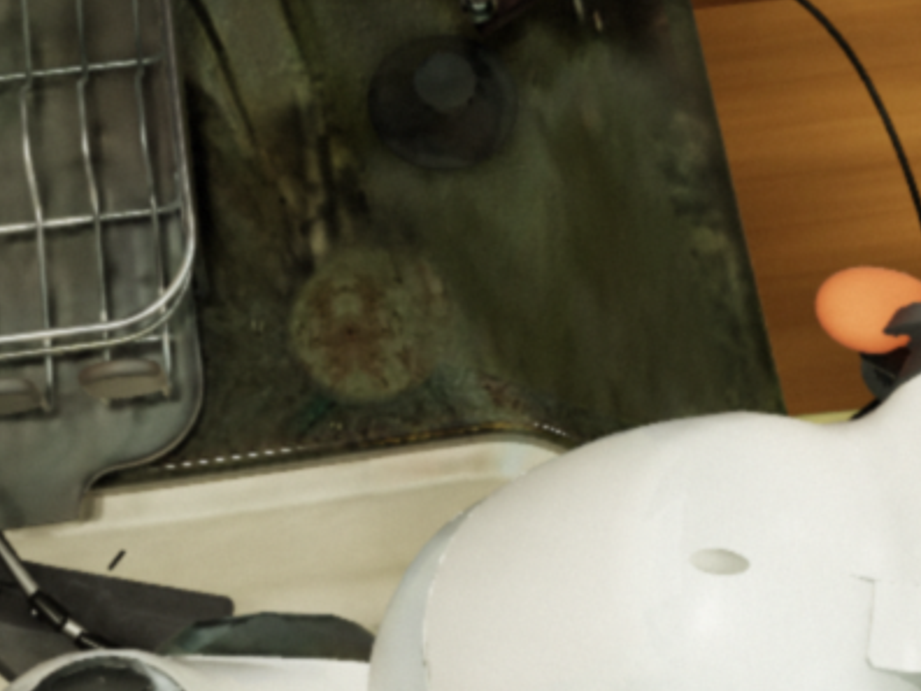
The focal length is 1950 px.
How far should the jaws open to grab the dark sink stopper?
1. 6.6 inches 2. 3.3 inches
2
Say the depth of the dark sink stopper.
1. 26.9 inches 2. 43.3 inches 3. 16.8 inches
2
